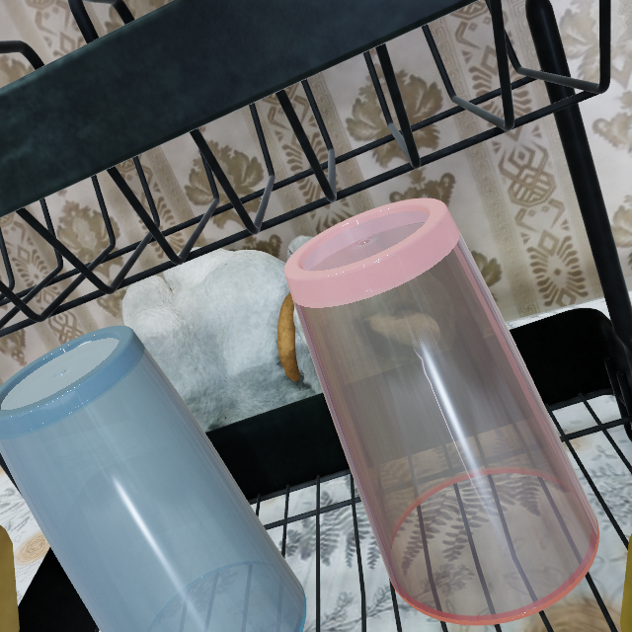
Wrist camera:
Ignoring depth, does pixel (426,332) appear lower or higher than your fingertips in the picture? Higher.
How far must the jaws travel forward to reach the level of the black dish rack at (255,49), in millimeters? 47 millimeters.
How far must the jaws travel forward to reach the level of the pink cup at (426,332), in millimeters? 154 millimeters.
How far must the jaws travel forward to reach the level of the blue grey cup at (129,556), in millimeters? 164 millimeters.
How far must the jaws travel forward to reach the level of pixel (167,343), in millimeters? 398 millimeters.
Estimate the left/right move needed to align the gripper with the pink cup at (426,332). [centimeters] Right 4.8 centimeters.
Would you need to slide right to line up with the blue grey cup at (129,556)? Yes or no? No.
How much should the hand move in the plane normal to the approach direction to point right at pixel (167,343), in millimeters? Left 63 millimeters; down 72 millimeters.
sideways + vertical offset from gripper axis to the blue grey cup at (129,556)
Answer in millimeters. Left 50 millimeters; down 93 millimeters.
